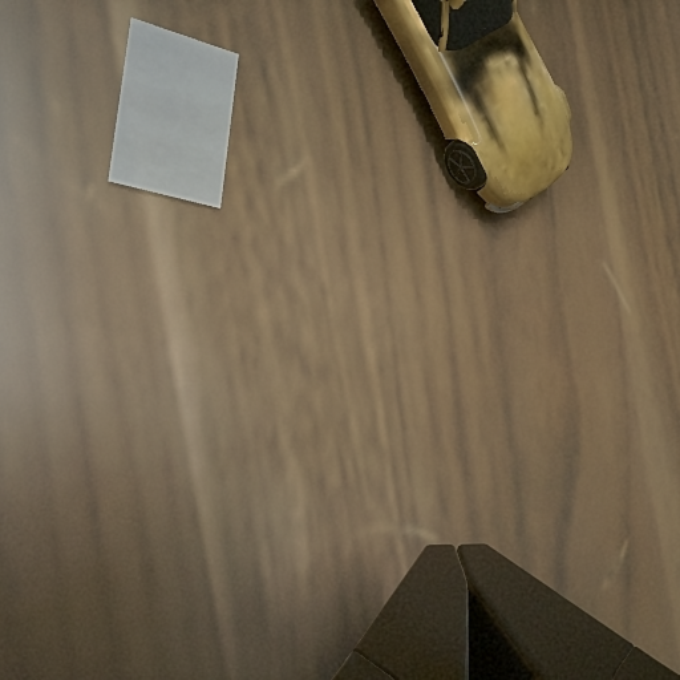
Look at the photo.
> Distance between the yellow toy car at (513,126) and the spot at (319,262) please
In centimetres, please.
4.7
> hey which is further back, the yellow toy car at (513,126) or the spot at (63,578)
yellow toy car at (513,126)
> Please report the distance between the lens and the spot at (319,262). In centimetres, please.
13.9
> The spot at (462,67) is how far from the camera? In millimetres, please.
143
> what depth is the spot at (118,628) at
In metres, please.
0.118
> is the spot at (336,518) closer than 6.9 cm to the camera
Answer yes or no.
No.
